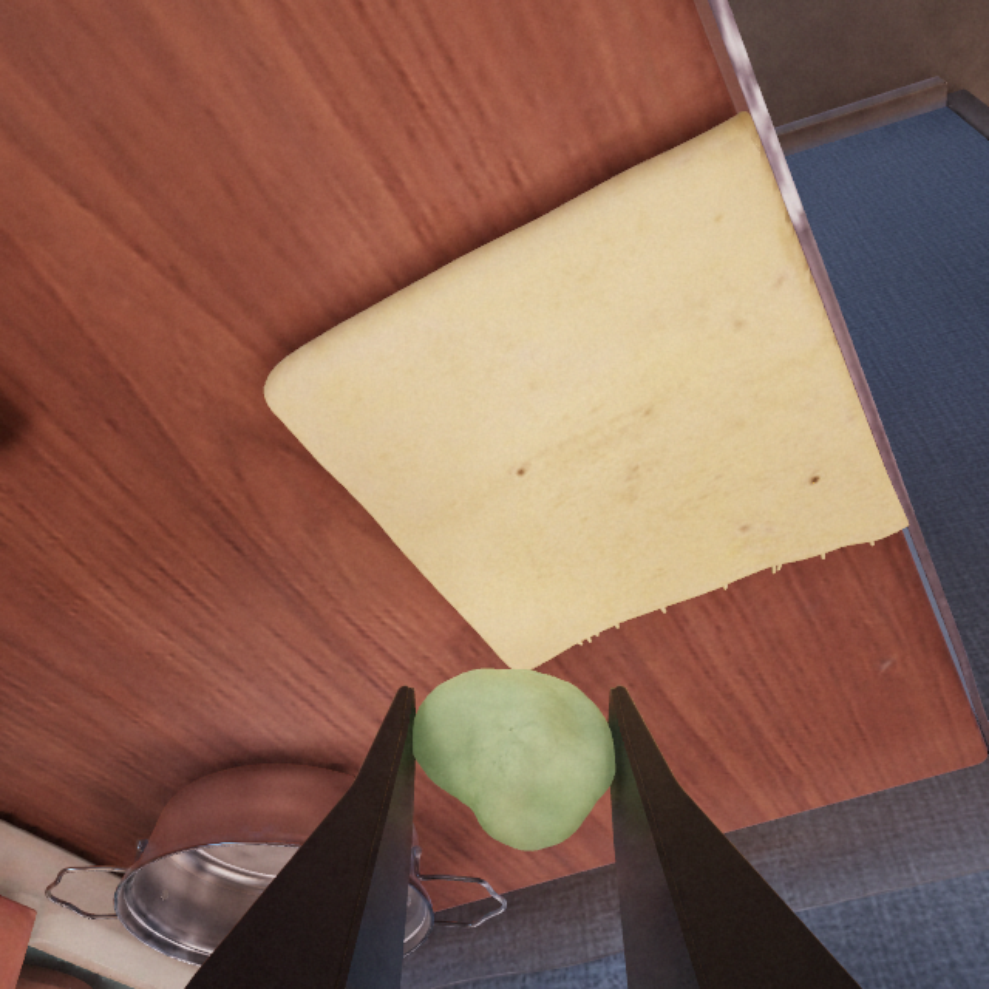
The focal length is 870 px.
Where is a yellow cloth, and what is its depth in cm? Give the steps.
Position in the image: (516, 421)
Edge pixels: (392, 540), (827, 317)
Size in the image = √((827 - 392)² + (540 - 317)²) = 489 px
Actual size ≈ 10.1 cm
Depth = focal length · actual size / size in the image = 870 · 10.1 / 489 = 18.0 cm
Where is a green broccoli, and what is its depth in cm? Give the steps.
Position in the image: (524, 788)
Edge pixels: (447, 680), (588, 812)
Size in the image = √((588 - 447)² + (812 - 680)²) = 193 px
Actual size ≈ 3.5 cm
Depth = focal length · actual size / size in the image = 870 · 3.5 / 193 = 15.8 cm
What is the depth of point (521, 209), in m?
0.16
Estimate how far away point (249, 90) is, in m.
0.14
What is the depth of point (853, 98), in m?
0.83
